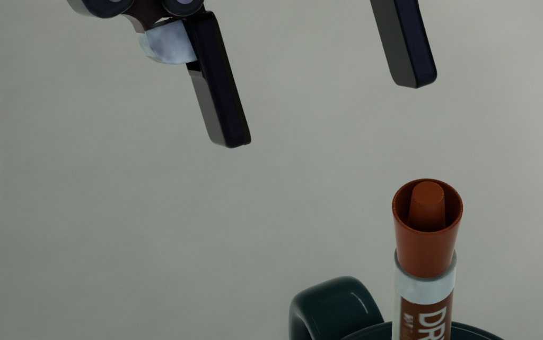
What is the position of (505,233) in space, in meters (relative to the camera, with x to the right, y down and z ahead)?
(0.092, 0.025, 0.763)

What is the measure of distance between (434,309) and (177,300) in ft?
0.743

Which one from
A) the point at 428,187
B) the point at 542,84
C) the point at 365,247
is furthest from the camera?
the point at 542,84

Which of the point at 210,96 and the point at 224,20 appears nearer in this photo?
the point at 210,96

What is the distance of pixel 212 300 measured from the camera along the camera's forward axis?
2.451ft

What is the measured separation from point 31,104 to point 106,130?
0.035 m

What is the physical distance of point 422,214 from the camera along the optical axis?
1.668ft

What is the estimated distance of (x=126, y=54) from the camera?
0.828 m

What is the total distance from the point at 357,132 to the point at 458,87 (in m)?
0.049

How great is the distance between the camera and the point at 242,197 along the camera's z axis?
0.778m

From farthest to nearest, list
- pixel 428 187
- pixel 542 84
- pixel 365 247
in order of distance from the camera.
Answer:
pixel 542 84
pixel 365 247
pixel 428 187

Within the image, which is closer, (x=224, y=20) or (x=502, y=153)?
(x=502, y=153)

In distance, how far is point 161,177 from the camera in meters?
0.786

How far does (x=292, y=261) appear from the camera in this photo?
0.758 metres

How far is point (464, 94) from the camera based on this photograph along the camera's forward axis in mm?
809

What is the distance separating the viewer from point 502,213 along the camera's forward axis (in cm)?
77.0

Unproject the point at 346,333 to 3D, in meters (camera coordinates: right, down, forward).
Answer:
(0.025, 0.054, 0.636)

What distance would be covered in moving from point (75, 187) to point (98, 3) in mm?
293

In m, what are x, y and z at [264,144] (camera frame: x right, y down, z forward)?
(-0.003, -0.011, 0.795)

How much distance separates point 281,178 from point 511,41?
0.123 metres

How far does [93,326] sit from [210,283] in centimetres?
4.9

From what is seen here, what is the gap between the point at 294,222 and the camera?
769mm
